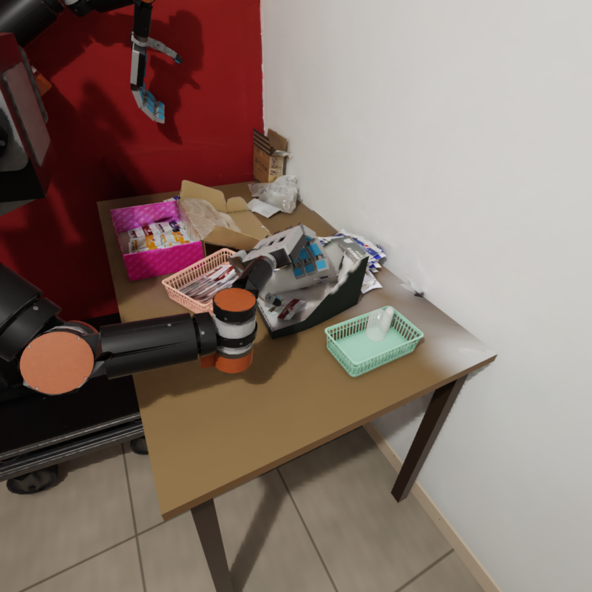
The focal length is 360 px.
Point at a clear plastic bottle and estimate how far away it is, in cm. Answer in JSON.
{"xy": [376, 320], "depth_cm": 80.9}
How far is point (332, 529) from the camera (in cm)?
119.9
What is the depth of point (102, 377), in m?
1.202
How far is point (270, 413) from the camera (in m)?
0.681
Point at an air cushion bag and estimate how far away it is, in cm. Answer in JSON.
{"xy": [287, 204], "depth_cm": 137.8}
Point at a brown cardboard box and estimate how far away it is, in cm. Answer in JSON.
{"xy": [264, 160], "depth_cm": 153.0}
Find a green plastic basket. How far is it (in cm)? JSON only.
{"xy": [366, 354], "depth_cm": 81.2}
